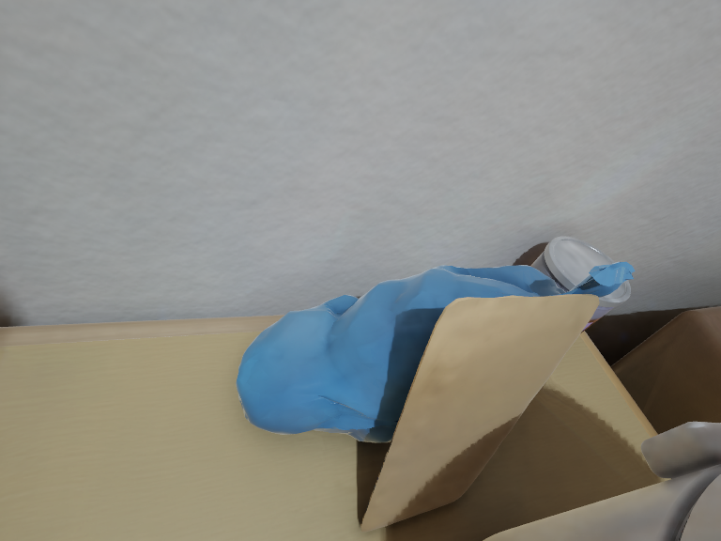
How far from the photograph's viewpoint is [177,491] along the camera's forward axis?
0.860 ft

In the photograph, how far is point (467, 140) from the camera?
0.980 ft

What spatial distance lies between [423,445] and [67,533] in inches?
8.85

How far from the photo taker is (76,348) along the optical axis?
1.000 feet

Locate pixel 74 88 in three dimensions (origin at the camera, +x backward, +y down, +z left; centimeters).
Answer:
(-20.5, -9.8, 15.4)

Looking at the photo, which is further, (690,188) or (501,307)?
(690,188)

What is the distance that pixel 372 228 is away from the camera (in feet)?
1.143

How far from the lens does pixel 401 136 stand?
0.280m

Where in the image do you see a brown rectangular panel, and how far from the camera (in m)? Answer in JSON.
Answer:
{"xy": [476, 393], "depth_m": 0.203}

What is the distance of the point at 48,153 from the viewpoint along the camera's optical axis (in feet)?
0.744

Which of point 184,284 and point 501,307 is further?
point 184,284

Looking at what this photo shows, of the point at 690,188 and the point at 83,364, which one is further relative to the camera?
the point at 690,188

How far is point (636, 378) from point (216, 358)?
556 mm

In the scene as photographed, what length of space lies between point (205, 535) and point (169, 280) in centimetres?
19.7

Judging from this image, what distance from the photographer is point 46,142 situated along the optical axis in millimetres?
222

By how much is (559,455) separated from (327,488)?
228mm

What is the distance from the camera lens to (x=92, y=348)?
0.308 meters

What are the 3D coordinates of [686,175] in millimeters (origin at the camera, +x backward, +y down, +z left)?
(-409, -102, -351)
